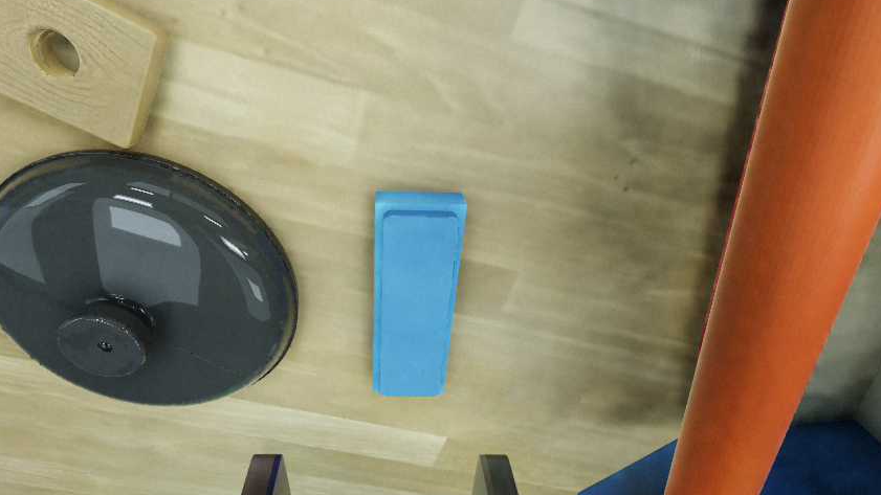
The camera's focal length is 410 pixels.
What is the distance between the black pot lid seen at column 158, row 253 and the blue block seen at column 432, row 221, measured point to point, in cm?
roughly 9.5 cm
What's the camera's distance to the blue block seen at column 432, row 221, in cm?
About 13.8 cm.
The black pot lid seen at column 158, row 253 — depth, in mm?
Approximately 142 mm.
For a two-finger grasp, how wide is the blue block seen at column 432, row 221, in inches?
It's about 1.2 in across.
